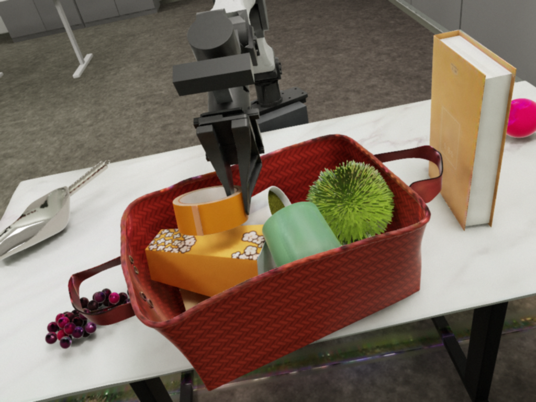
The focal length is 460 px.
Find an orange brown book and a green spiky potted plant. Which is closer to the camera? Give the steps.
Orange brown book: pixel (466, 185), depth ≈ 69.1 cm
Green spiky potted plant: pixel (356, 198), depth ≈ 59.1 cm
Comparison: 59.1 < 69.1
Closer to the camera: green spiky potted plant
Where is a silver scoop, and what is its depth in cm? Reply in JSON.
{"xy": [39, 215], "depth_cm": 93.9}
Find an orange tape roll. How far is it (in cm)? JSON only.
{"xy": [203, 212], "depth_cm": 55.9}
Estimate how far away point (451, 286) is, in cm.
65.0
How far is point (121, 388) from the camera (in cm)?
143.2
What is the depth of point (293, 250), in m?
0.528
